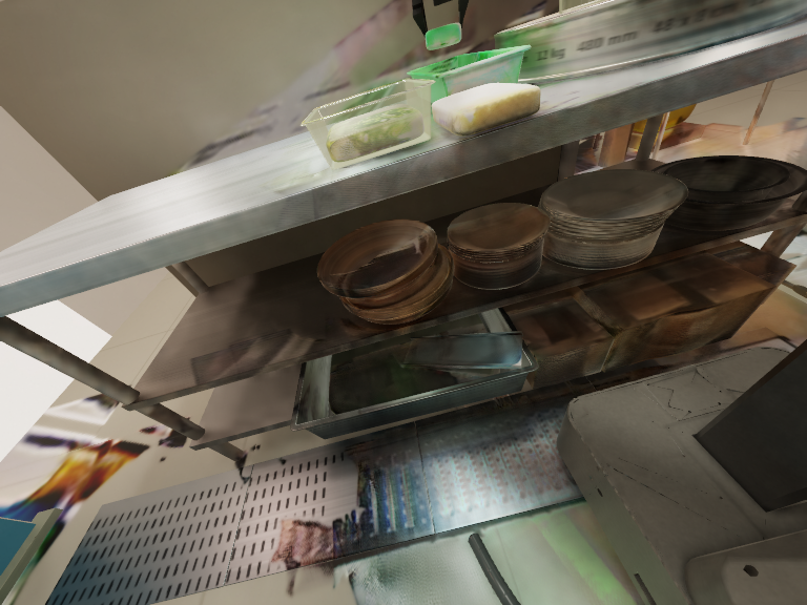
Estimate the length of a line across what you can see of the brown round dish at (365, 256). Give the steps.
True size ~ 27.6 cm
Edges: (321, 282), (436, 236)
Apparent size = sqrt((436 - 321)**2 + (282 - 236)**2) = 124 px
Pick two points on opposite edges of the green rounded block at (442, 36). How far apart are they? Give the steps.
True size ~ 7.5 cm
Edges: (425, 41), (461, 31)
Apparent size = sqrt((461 - 425)**2 + (41 - 31)**2) = 37 px
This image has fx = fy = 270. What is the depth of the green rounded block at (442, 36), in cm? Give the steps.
Depth = focal length * true size / apparent size = 270 * 7.5 / 37 = 54.7 cm
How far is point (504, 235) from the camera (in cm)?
62.7
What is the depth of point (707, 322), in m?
0.607
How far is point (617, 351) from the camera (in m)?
0.635
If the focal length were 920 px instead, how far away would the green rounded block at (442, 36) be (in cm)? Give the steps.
Depth = focal length * true size / apparent size = 920 * 7.5 / 37 = 186.5 cm
